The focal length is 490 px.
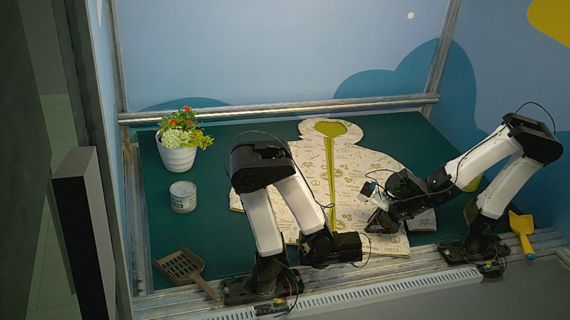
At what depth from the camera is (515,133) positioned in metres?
1.10

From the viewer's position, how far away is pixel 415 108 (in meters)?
2.07

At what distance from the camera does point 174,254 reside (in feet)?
4.15

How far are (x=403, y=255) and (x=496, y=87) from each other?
0.73 m

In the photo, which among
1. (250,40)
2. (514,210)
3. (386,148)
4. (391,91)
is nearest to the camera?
(514,210)

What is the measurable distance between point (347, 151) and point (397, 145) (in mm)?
216

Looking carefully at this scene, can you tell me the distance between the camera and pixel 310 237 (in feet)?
3.50

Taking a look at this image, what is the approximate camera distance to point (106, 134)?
567 mm

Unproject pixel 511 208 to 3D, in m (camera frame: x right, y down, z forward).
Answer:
(0.721, 0.153, 1.550)

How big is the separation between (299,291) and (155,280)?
354 millimetres

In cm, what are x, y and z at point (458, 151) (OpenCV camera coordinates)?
(64.3, -3.2, 180.5)

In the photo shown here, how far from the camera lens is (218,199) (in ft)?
4.80

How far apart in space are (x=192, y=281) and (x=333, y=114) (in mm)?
1000

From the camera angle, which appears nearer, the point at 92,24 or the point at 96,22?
the point at 92,24

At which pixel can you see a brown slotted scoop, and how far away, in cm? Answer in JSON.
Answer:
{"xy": [189, 278], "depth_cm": 117.6}

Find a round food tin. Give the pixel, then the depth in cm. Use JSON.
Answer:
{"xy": [185, 192], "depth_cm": 138.5}

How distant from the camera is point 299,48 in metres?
1.73

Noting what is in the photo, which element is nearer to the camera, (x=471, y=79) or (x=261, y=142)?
(x=261, y=142)

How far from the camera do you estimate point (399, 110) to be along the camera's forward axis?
2062 mm

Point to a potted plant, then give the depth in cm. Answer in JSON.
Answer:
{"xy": [182, 145], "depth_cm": 145.6}
